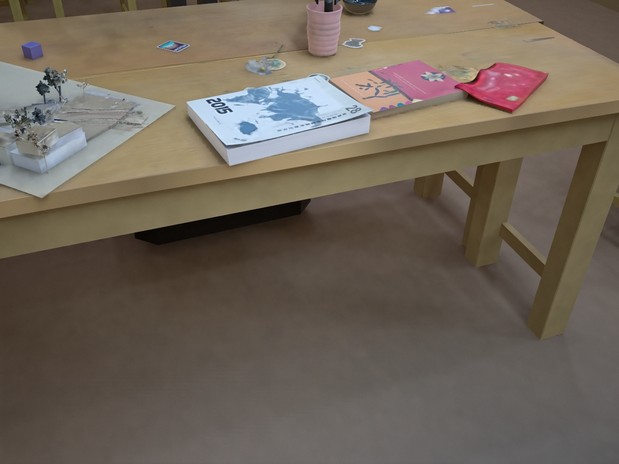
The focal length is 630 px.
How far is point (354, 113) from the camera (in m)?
1.116
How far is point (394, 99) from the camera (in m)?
1.216
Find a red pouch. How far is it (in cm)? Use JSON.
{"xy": [523, 81], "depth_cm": 131.3}
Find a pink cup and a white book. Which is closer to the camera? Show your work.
Pink cup: at (330, 31), depth ≈ 138.6 cm
White book: at (290, 108), depth ≈ 114.5 cm
Depths: 114.5 < 138.6
Answer: white book
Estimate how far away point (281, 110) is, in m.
1.137
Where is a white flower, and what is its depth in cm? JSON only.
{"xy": [260, 65], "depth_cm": 134.0}
